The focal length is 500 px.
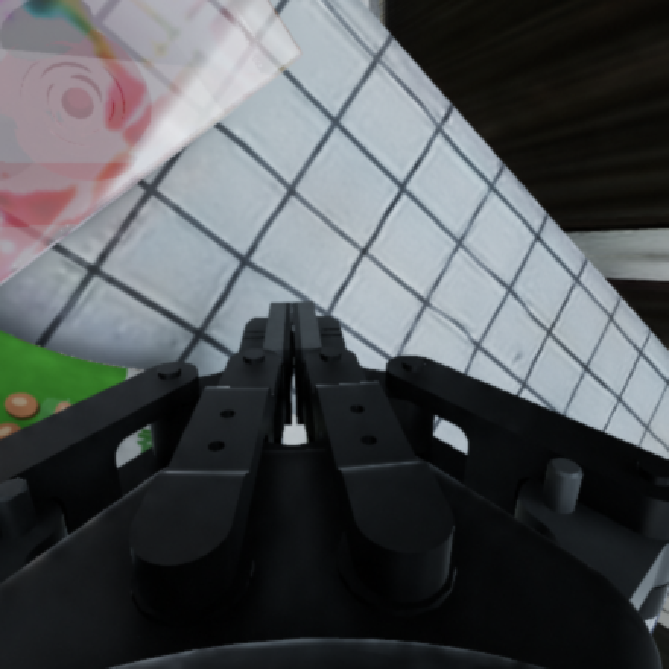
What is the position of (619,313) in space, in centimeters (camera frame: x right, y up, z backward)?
(19.7, 1.5, -35.4)

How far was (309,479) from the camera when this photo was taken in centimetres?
8.0

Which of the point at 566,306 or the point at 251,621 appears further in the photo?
the point at 566,306

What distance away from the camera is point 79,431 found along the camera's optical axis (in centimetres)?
8.9

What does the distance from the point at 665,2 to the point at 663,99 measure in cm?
9.0

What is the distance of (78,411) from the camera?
0.310 ft

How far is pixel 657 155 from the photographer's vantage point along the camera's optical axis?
1.742 ft

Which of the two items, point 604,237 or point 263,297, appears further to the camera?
point 604,237

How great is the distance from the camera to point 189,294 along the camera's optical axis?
0.20 metres

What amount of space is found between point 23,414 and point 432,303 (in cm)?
19.3

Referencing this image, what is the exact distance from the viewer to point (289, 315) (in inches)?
5.61

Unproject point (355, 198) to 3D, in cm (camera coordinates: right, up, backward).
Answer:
(1.0, 6.5, -23.6)

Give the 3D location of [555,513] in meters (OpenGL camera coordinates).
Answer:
(0.035, -0.029, -0.083)

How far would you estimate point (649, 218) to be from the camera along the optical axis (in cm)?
55.3

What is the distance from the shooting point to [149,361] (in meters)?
0.20

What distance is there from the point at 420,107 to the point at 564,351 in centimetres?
18.3

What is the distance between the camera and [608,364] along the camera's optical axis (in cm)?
35.5

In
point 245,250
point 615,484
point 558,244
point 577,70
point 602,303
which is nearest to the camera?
point 615,484

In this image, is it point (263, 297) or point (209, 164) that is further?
point (263, 297)

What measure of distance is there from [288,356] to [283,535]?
5.8cm

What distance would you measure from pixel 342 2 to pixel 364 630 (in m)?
0.24

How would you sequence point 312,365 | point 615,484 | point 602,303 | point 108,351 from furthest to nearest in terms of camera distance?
point 602,303 > point 108,351 > point 312,365 > point 615,484
